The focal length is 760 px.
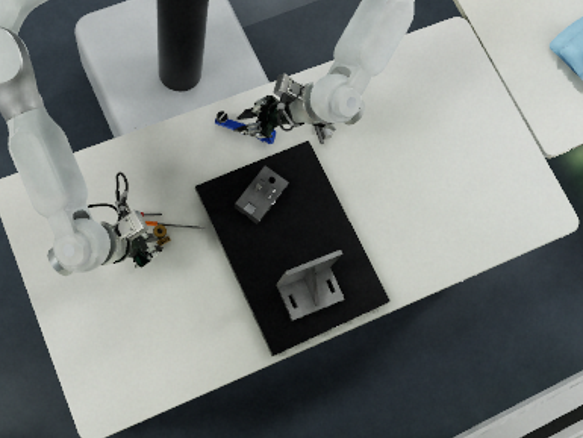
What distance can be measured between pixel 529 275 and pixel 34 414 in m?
1.597

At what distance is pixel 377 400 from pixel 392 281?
2.518 ft

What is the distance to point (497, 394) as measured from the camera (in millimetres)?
2388

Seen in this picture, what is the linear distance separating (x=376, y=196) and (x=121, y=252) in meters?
0.615

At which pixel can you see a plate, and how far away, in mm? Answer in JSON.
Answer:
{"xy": [312, 214], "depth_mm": 1665}

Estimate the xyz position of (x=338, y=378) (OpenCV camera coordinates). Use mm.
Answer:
(141, 481, 2322)

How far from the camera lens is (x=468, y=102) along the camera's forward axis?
1.830 m

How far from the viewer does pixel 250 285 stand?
5.247 feet

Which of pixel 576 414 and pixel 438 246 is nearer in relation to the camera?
pixel 438 246

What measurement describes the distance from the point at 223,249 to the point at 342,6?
4.537 ft

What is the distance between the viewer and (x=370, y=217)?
67.29 inches

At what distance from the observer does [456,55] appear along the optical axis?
1861 mm

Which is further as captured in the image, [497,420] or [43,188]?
[497,420]

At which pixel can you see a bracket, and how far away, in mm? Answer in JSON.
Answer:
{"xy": [306, 290], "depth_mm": 1602}

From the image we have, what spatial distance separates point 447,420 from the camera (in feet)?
7.679

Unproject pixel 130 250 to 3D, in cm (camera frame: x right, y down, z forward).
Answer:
(-30.6, 6.1, 143.1)

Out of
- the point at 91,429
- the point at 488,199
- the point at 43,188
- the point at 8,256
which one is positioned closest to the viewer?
the point at 43,188

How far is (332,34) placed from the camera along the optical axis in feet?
8.694

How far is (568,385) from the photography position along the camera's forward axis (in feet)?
7.056
